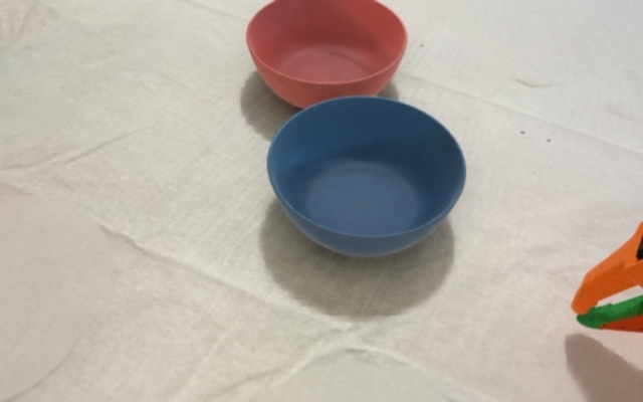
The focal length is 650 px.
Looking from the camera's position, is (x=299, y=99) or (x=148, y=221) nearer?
(x=148, y=221)

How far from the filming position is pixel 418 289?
40.6 cm

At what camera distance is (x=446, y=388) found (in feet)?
1.19

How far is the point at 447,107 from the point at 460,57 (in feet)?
0.23

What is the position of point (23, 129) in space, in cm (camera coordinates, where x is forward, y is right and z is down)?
(49.7, -22.9, -5.5)

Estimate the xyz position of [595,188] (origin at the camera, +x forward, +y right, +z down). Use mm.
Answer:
(466, 197, -9)

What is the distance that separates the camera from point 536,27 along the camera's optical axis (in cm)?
59.7

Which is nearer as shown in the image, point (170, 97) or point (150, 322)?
point (150, 322)

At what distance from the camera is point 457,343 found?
1.254 ft

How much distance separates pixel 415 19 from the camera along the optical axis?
602mm

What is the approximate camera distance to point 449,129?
50.4 cm

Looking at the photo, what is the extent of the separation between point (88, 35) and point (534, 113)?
1.282ft

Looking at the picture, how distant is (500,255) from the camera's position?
0.42 metres

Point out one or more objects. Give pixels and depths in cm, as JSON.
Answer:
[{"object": "blue bowl", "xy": [382, 179], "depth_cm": 46.4}]

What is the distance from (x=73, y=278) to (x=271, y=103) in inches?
8.14

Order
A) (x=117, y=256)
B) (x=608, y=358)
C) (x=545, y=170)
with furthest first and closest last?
(x=545, y=170) > (x=117, y=256) > (x=608, y=358)

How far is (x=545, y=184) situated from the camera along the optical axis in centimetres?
46.7

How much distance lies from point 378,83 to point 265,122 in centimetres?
9.3
